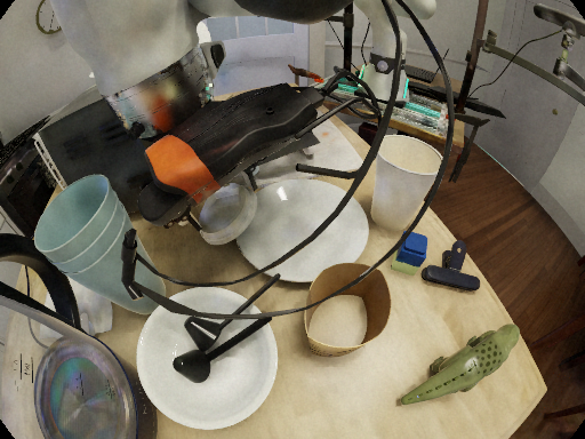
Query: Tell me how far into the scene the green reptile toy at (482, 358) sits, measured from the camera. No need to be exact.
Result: about 6 inches
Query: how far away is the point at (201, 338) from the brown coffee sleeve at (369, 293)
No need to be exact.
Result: about 7 inches
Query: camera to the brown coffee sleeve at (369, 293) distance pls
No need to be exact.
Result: about 9 inches
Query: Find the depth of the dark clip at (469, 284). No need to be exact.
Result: about 10 inches
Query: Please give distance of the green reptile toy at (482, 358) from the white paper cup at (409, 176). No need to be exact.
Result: about 8 inches
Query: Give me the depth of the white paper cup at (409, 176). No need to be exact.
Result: about 9 inches
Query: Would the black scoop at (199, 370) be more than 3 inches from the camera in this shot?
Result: yes
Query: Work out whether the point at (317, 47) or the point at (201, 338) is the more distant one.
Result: the point at (317, 47)
